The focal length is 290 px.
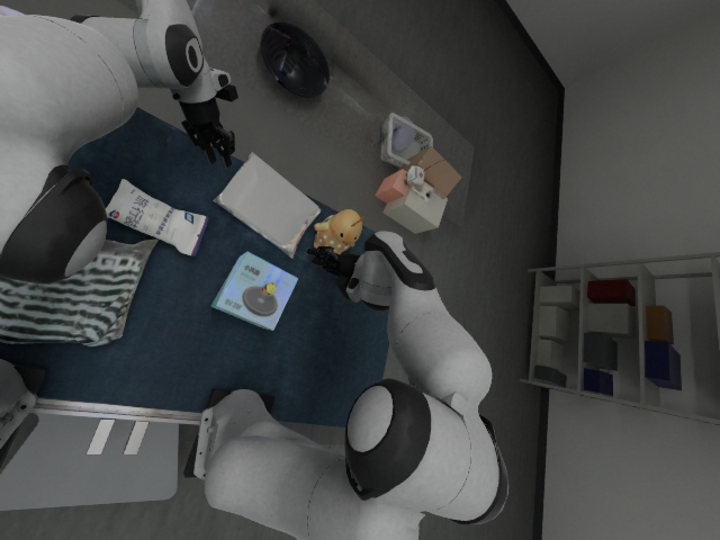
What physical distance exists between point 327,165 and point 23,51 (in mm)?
1777

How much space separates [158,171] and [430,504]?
2.974ft

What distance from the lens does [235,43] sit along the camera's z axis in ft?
5.47

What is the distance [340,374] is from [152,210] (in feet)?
2.40

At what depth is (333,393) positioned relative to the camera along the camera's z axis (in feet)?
3.27

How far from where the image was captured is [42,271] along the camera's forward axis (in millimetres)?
267

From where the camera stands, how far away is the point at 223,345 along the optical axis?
0.82 metres

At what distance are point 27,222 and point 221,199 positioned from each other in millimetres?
617

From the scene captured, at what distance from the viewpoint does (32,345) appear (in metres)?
0.61

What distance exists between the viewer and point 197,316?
2.584 ft

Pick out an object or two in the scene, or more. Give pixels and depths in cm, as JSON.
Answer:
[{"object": "black basin", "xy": [280, 45], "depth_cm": 176.5}, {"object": "yellow plush dinosaur", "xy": [336, 227], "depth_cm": 87.5}, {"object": "white packet", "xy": [160, 226], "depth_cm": 72.2}]

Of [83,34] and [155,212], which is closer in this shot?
[83,34]

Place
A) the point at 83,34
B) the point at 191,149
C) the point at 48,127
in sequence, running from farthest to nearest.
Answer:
the point at 191,149 > the point at 83,34 > the point at 48,127

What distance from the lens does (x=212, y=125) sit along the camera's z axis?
2.204ft

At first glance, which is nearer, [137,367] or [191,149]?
[137,367]

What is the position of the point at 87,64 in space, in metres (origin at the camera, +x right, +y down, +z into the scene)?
(-0.266, -0.200, 0.286)

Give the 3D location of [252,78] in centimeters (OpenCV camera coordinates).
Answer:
(-62.3, -111.2, 170.4)

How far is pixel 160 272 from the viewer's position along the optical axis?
750 mm
